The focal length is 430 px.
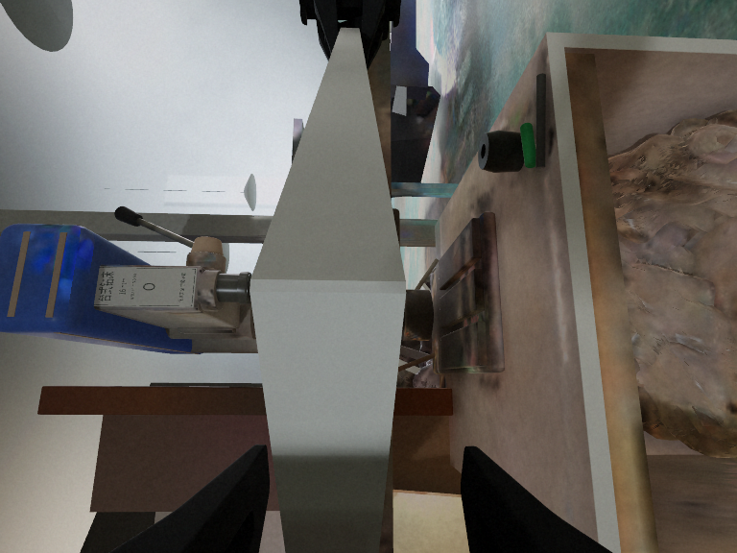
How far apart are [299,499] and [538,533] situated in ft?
0.127

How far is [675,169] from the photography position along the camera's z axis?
576 mm

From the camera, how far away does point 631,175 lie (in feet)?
1.975

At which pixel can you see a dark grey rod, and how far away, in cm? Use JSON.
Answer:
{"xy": [542, 156], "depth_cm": 46.9}

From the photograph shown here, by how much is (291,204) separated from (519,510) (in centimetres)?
6.4

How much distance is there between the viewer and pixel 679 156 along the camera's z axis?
0.574m

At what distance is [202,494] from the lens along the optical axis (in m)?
0.079

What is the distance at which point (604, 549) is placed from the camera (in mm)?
63

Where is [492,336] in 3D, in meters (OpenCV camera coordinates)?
(0.171, 0.082, 0.594)

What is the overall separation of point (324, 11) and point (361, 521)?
1.399 feet

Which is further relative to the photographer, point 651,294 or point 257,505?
point 651,294

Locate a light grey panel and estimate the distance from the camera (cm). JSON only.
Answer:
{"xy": [337, 473], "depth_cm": 6.9}

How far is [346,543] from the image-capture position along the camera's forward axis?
0.269 ft

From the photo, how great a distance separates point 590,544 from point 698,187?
2.319ft

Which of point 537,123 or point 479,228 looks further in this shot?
point 479,228

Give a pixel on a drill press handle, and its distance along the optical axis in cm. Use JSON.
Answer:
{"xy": [121, 213], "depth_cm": 76.1}

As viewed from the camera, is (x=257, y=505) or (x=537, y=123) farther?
(x=537, y=123)

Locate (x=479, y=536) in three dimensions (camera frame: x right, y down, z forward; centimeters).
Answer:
(2.4, 5.6, 9.4)

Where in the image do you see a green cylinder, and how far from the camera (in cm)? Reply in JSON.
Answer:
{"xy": [527, 129], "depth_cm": 49.9}

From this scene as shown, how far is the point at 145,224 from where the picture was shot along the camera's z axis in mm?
748

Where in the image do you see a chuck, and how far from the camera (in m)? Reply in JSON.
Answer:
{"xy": [496, 158], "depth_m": 0.525}

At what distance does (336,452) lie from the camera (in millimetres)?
66
